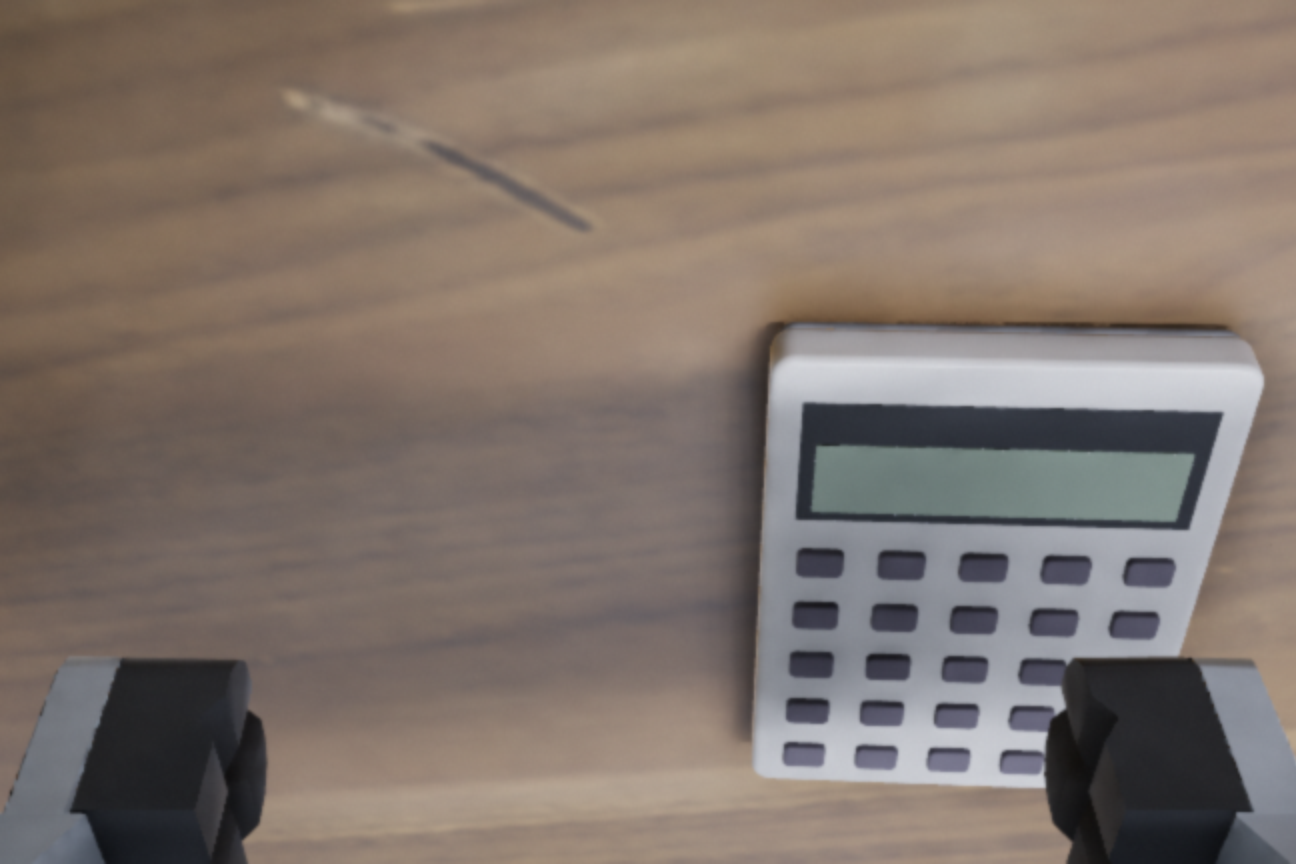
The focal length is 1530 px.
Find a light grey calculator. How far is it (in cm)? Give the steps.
Pixel: (1041, 443)
Endpoints: (762, 544), (1207, 561)
Apparent span = sqrt((1207 - 762)^2 + (561 - 544)^2) = 445 px
True span ≈ 5.8 cm
Depth = focal length * true span / apparent span = 1530 * 5.8 / 445 = 19.9 cm
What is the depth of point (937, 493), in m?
0.192
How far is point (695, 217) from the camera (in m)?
0.180
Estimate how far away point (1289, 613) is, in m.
0.216
